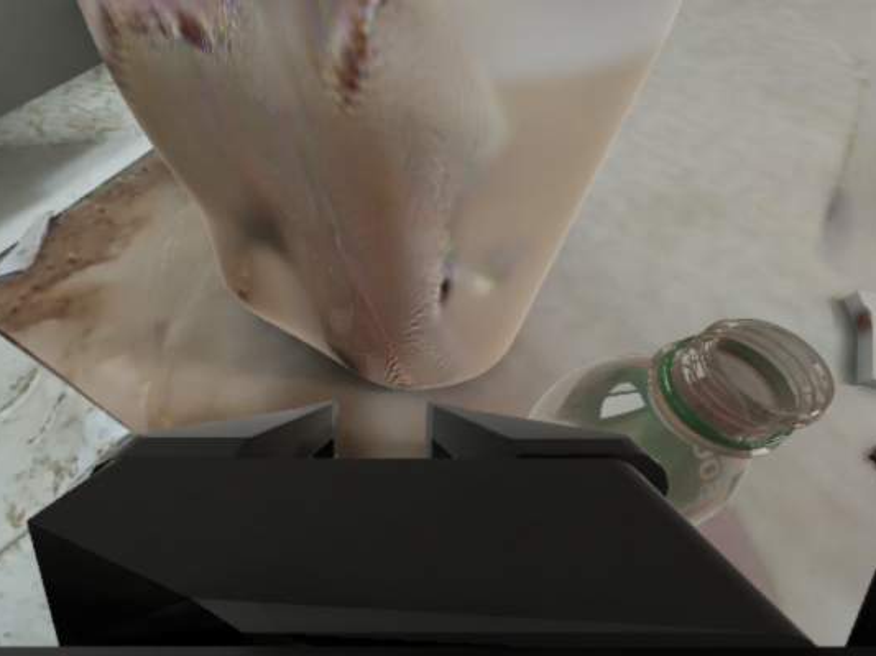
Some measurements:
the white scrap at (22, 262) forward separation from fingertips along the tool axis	27.1 cm.
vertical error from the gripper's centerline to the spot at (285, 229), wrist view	Up 6.0 cm.
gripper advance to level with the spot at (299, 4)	1.1 cm.
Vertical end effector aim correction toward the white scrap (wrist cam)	Up.
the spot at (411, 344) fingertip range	11.0 cm.
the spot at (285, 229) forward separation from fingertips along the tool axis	9.1 cm.
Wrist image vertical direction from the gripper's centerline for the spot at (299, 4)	Up.
